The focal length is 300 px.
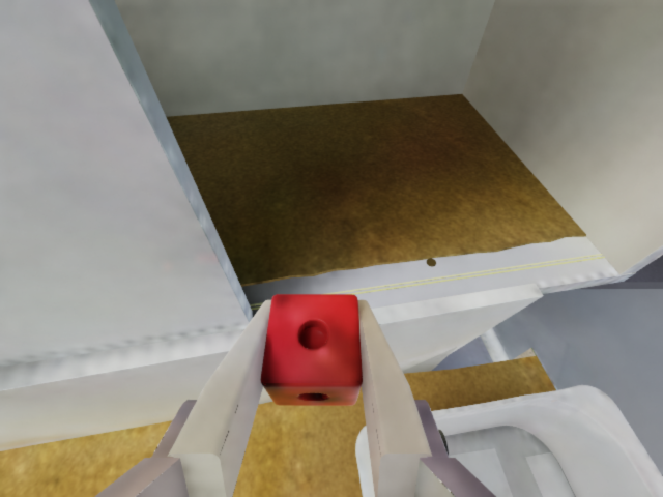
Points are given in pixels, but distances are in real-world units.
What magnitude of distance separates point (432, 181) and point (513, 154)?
0.126 m

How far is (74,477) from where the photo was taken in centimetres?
37.2

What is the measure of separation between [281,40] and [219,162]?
174 mm

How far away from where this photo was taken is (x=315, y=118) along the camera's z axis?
0.429m

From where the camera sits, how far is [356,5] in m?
0.363

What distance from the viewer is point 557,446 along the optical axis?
37.0 cm

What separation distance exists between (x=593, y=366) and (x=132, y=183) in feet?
2.864

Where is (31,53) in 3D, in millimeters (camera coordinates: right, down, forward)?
(-82, -53, 82)

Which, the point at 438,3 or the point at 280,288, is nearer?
the point at 280,288

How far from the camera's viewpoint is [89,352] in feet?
0.744

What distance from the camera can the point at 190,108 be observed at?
42.5 cm

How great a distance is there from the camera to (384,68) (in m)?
0.427

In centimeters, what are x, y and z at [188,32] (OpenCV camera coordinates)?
(-17.1, -25.7, 35.6)

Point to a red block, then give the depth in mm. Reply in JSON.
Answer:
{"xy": [322, 374], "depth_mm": 99}

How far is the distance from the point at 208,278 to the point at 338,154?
0.256 m

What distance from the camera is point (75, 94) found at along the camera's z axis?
3.59 inches

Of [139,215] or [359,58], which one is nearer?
[139,215]

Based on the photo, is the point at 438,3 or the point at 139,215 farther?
the point at 438,3
